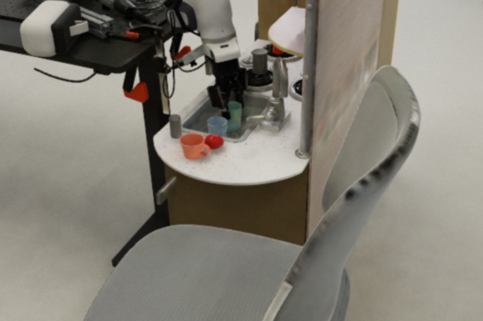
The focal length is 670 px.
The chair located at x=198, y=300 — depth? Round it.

about 4 feet

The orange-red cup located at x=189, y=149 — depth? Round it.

about 5 feet

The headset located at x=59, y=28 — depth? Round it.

about 5 feet

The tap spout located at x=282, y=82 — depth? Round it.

about 5 feet

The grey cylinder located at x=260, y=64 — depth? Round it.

about 6 feet

